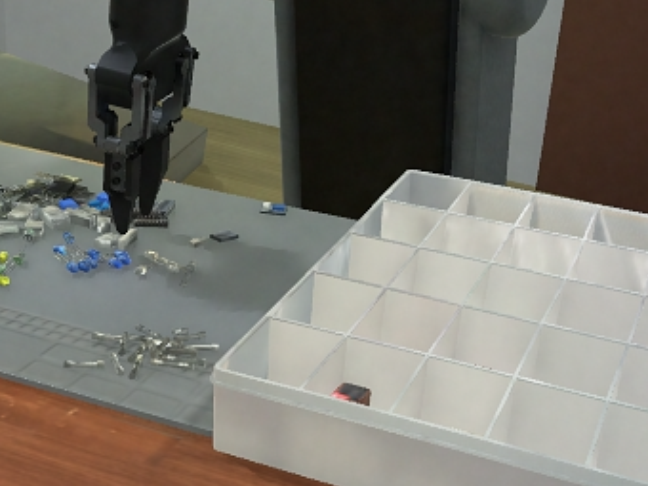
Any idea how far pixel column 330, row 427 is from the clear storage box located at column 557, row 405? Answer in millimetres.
Around 113 millimetres.

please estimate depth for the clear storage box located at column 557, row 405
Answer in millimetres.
Its depth is about 557 millimetres.

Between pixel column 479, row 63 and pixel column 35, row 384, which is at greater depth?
Pixel column 479, row 63, I'd say.

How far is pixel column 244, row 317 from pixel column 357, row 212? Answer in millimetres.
Looks like 460 millimetres.

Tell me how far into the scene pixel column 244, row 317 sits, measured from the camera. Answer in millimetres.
About 686 millimetres from the camera.

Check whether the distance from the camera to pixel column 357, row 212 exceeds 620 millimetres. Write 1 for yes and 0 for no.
1

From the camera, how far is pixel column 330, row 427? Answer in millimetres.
About 534 millimetres from the camera.

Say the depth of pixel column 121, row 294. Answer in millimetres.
Estimated at 703 millimetres.

